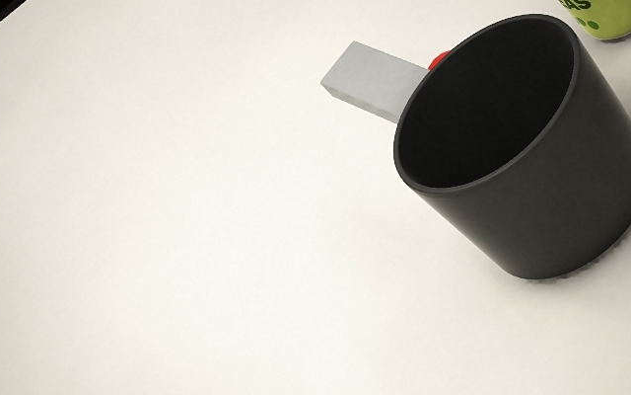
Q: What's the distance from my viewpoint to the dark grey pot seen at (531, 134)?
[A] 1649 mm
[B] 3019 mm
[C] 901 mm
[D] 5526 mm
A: C
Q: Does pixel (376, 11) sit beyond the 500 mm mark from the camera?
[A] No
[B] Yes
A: B
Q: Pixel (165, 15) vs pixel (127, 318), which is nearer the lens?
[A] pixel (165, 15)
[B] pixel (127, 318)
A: B
